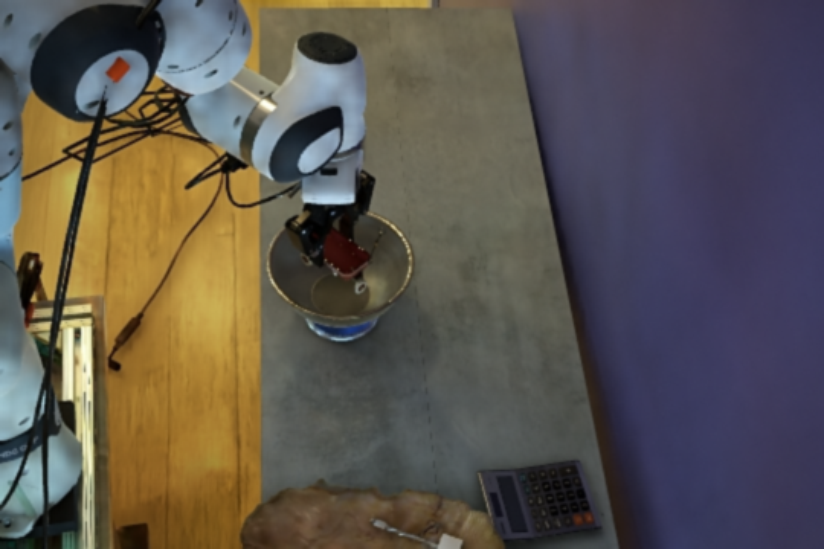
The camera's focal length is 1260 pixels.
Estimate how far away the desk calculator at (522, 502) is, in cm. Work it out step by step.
Real size: about 14.0 cm
Endpoints: (486, 508), (590, 493)
Apparent size = sqrt((590 - 486)^2 + (508 - 493)^2) = 105 px
Depth = focal length * real size / apparent size = 1260 * 14.0 / 105 = 168.0 cm
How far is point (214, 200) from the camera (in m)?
2.888
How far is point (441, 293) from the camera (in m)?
1.823
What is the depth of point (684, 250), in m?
1.371
